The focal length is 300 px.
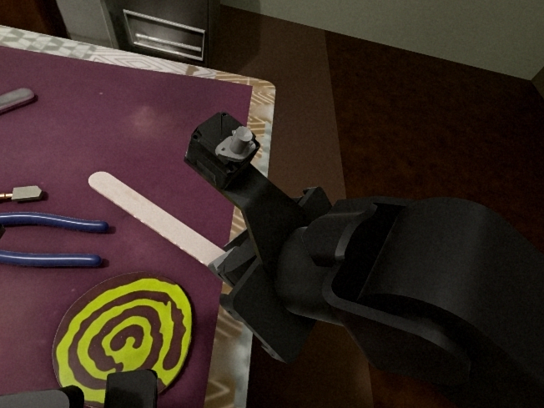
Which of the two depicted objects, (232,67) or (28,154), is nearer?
(28,154)

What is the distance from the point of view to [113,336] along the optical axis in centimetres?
25.8

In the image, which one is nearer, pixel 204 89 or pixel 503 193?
pixel 204 89

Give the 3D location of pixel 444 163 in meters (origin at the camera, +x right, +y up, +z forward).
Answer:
(1.021, 0.227, 1.679)

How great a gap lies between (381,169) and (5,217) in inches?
60.04

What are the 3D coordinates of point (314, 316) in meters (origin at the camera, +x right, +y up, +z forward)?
(0.025, -0.064, 0.160)

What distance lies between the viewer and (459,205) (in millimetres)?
124

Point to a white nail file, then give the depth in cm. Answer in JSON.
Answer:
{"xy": [135, 205], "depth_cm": 28.4}

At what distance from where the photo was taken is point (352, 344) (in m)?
1.000

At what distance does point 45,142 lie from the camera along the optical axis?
1.249 ft

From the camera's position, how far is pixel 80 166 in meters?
0.368

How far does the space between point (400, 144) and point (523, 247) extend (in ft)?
5.757

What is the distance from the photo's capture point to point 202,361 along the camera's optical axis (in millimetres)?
262

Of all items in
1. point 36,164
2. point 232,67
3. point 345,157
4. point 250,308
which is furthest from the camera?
point 232,67

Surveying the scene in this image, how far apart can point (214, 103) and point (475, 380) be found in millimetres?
456

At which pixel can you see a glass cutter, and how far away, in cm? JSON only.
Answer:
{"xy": [18, 195], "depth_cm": 32.5}

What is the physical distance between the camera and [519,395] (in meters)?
0.100

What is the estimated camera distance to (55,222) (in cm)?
30.9

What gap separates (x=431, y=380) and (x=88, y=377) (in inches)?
10.03
